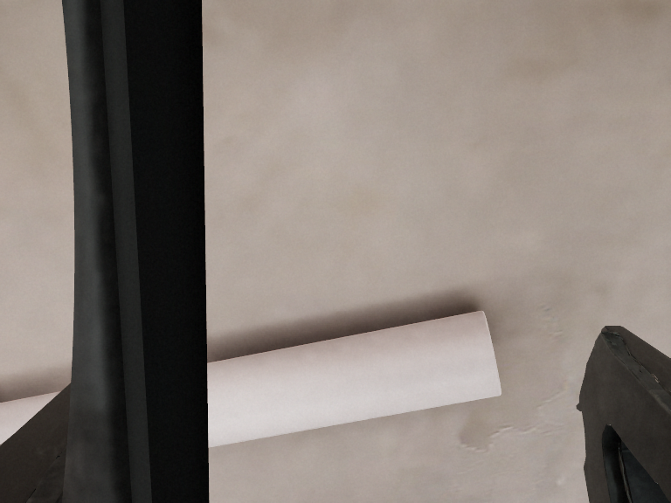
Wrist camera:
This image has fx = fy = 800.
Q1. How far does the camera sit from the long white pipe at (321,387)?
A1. Its depth is about 28.1 centimetres.

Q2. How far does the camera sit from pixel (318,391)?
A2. Its depth is about 28.1 centimetres.

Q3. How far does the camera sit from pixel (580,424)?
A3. Its depth is about 33.9 centimetres.

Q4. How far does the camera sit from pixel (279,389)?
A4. Its depth is about 28.3 centimetres.

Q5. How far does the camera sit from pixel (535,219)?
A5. Its depth is about 27.4 centimetres.

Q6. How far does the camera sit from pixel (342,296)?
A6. Its depth is about 29.3 centimetres.

